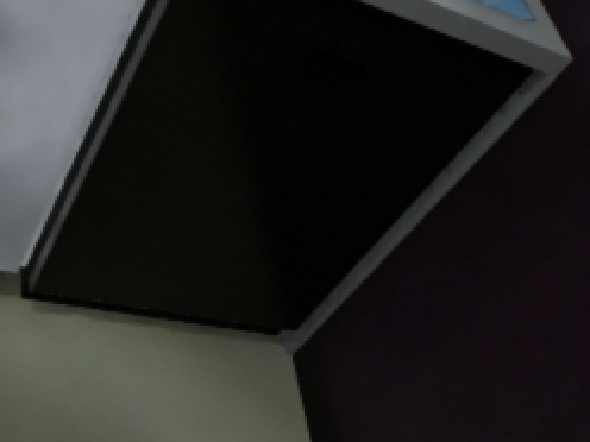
Along the camera's viewing axis, the dishwasher at pixel (x=341, y=98) is 4.5 feet out.
Straight-line distance, the dishwasher at pixel (x=341, y=98) to pixel (x=201, y=234): 1.3 feet.
The range from the camera to pixel (x=469, y=188) is 5.1 feet.
Going straight from pixel (x=324, y=241) to pixel (x=170, y=367) covers 1.4 feet.
Comparing pixel (x=117, y=191) and pixel (x=120, y=34), the smaller distance from the camera belongs to pixel (x=120, y=34).
The Euclidean distance from pixel (x=120, y=34) to pixel (x=117, y=191) measures 1.0 feet.
The range from the camera to pixel (x=170, y=367) is 5.8 feet.
